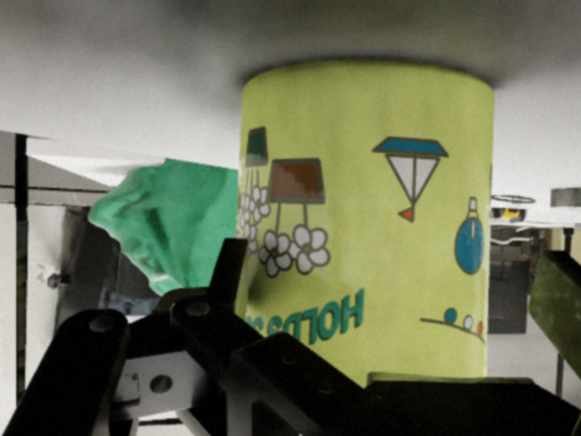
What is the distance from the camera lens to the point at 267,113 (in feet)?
0.51

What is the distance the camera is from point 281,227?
0.15 m

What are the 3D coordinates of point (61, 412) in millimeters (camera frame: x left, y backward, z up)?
(36, -84, -30)

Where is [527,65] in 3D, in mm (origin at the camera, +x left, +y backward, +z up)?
(-65, -145, 42)

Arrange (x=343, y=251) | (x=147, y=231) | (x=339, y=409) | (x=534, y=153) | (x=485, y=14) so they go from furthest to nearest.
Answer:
(x=147, y=231)
(x=534, y=153)
(x=343, y=251)
(x=485, y=14)
(x=339, y=409)

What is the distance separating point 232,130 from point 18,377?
1.47 meters

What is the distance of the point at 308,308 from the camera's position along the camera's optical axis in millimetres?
145

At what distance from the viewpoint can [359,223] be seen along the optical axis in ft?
0.47

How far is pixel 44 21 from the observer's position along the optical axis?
12.9 cm

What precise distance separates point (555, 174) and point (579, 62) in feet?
1.06

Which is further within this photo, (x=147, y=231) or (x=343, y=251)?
(x=147, y=231)

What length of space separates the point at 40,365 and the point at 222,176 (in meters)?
0.66

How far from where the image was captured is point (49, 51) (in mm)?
153

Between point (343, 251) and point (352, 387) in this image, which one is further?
point (343, 251)

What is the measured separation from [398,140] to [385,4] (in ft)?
0.14

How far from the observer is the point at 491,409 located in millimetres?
91

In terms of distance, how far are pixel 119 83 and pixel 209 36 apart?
66mm

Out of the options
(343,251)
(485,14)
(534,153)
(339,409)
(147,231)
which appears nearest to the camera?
(339,409)

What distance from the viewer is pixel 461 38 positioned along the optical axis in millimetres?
126

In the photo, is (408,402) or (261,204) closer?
(408,402)

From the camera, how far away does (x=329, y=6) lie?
0.11m

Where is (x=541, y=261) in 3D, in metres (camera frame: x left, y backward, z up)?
(-0.073, -0.154, -0.013)

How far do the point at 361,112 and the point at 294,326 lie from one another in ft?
0.20
